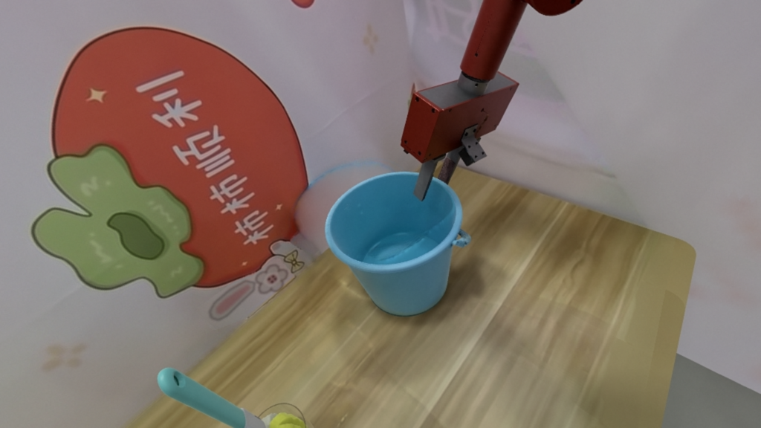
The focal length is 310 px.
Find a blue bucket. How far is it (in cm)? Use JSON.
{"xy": [373, 222], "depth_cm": 58.1}
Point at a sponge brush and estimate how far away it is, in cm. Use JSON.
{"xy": [198, 401], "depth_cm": 24.9}
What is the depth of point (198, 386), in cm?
25.8
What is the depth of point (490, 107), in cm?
41.0
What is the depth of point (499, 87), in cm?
40.2
